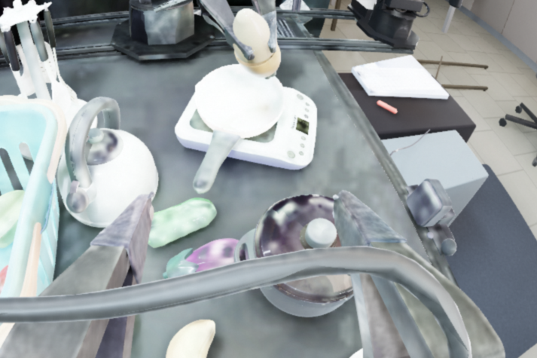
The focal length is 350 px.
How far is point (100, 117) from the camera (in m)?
0.504
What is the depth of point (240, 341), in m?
0.282
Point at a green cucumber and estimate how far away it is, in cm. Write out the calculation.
Pixel: (180, 224)
Endpoints: (172, 206), (185, 235)
Apparent size = √((185 − 172)² + (235 − 206)²) = 32 px
Physical size ≈ 3.3 cm
Distance = focal length × physical size ÷ apparent size = 350 × 3.3 ÷ 32 = 36.1 cm
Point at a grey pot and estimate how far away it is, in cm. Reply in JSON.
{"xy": [286, 307], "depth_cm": 28.5}
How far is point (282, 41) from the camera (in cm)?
67.1
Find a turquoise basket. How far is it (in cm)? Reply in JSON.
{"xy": [49, 134], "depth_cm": 28.1}
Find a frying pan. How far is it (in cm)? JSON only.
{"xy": [257, 99], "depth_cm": 47.2}
